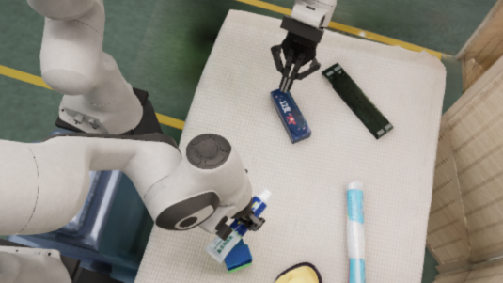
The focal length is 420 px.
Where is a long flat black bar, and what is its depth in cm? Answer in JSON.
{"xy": [377, 125], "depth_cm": 125.3}
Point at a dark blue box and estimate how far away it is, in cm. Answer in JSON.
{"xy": [300, 129], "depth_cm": 120.0}
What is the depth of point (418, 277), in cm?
113.8
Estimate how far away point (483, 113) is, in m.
1.20
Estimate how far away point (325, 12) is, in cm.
89.1
